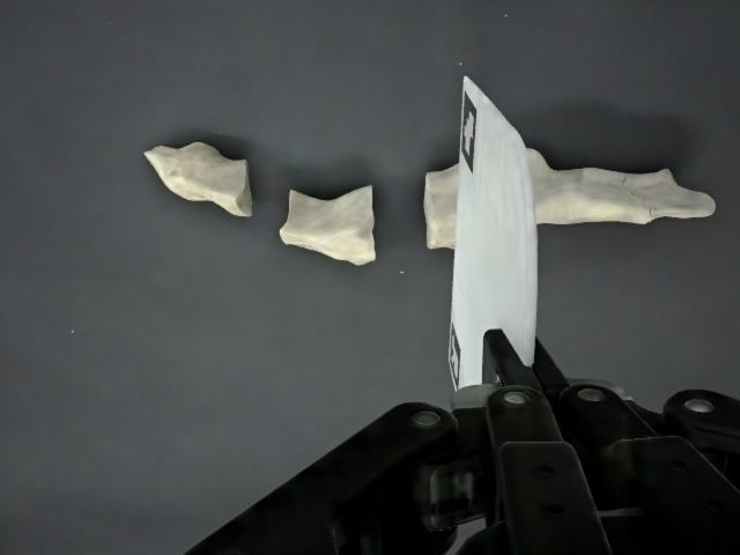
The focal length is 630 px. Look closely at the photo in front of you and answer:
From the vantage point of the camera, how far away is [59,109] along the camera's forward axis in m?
0.259

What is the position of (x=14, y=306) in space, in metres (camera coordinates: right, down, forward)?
(-0.173, 0.014, 0.305)

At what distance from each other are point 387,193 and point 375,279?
0.141 ft

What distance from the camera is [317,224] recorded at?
0.258 m

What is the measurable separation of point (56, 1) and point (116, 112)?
45mm

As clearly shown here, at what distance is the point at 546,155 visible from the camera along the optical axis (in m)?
0.265

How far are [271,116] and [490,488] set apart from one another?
0.187m

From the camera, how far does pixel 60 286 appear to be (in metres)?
0.299

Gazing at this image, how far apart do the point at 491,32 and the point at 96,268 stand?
20.4 centimetres

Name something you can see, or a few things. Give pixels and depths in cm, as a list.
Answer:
- white scraper (498, 256): 16.3 cm

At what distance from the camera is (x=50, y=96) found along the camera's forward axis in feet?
0.842

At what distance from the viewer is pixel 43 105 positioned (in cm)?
25.8

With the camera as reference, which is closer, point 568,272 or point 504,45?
point 504,45

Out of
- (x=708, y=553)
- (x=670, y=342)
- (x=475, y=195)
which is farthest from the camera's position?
(x=670, y=342)

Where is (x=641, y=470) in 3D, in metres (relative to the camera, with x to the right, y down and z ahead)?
(0.040, 0.029, 0.094)

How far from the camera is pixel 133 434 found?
34.3 cm

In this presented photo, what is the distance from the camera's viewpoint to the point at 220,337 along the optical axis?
1.023 feet

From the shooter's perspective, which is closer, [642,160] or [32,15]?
[32,15]
